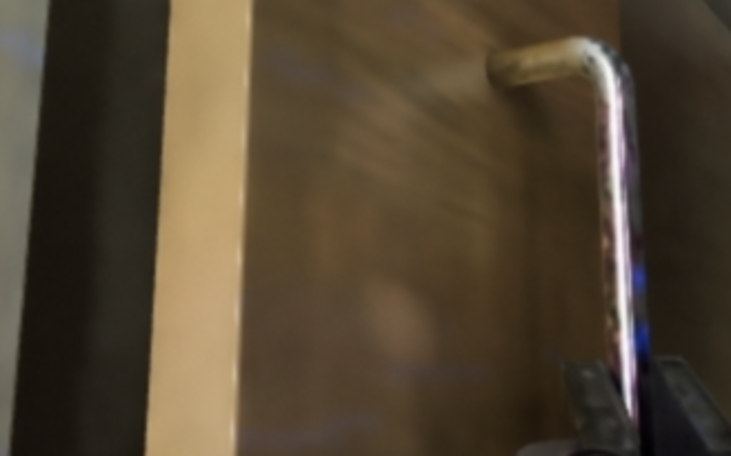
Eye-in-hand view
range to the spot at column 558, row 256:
8.0in.
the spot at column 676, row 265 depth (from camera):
18.0in.
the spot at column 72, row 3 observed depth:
15.3in.
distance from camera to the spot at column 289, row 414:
5.0in.
